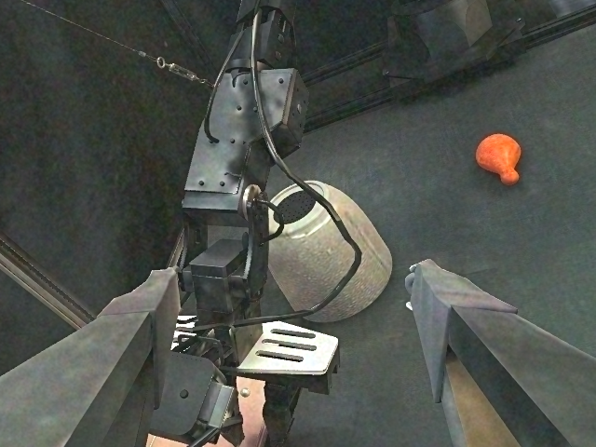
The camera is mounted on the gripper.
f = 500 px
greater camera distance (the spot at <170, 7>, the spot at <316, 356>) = The spot at <170, 7>
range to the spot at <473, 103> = 27 inches
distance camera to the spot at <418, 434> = 15 inches
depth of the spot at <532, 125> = 23 inches
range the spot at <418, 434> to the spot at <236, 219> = 9 inches
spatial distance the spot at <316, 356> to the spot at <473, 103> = 18 inches
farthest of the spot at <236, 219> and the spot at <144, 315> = The spot at <236, 219>
